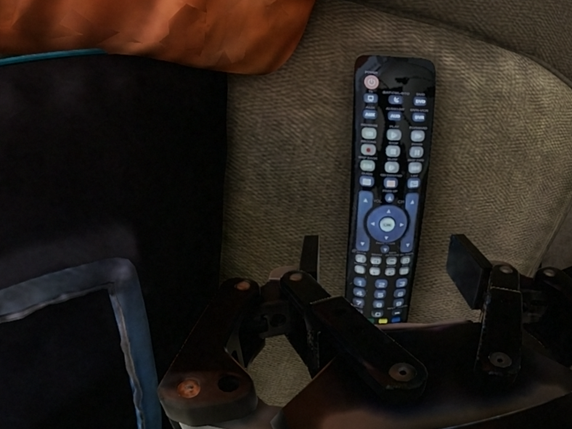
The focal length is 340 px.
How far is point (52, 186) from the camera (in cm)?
10.2
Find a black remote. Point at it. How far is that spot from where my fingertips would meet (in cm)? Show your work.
Where the fingertips would meet: pixel (383, 247), depth ≈ 17.1 cm
Black remote: pixel (404, 145), depth ≈ 19.2 cm
Ahead = object depth - fingertip depth = 19.2 - 17.1 = 2.1 cm
Right of the fingertips ≈ 1.6 cm
Down from the fingertips ≈ -5.5 cm
Total distance = √(ahead² + right² + down²) = √(2.1² + 1.6² + (-5.5)²) = 6.1 cm
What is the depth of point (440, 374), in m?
0.07
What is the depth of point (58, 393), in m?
0.10
